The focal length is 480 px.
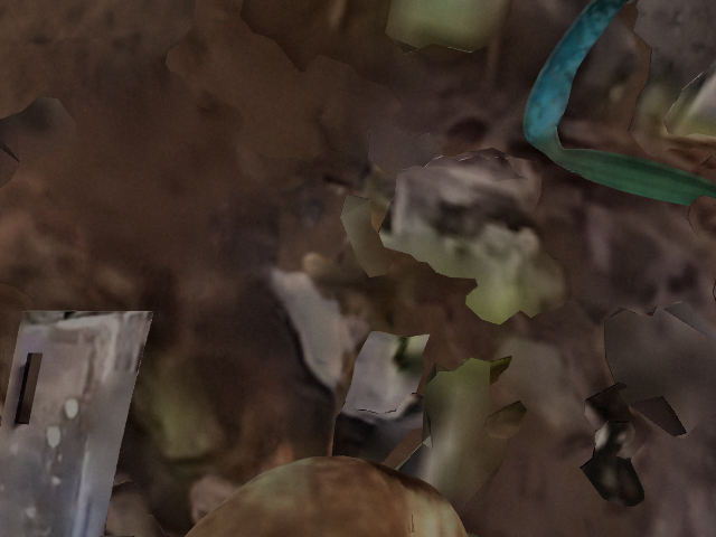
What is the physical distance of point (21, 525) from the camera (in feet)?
0.429

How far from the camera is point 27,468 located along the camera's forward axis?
131mm

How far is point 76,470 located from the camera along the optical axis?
0.129m

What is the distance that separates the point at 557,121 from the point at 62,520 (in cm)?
16.7

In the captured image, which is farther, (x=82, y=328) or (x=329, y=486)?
(x=82, y=328)

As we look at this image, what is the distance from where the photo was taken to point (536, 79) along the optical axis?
123 mm

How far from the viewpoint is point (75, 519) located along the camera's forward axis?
0.128m

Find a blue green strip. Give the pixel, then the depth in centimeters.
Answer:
[548, 94], 12.0 centimeters

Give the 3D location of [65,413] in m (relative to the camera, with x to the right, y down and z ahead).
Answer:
(-0.079, 0.039, 0.129)

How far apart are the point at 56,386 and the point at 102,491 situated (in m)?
0.031

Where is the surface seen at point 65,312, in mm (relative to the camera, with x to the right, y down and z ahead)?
(-80, 12, 130)

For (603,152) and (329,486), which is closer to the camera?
(329,486)

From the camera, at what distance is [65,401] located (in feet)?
0.424

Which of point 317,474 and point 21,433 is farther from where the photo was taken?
point 21,433

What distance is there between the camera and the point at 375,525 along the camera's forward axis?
0.062 m

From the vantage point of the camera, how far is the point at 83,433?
12.8 centimetres

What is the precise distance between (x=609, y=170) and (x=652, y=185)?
11mm
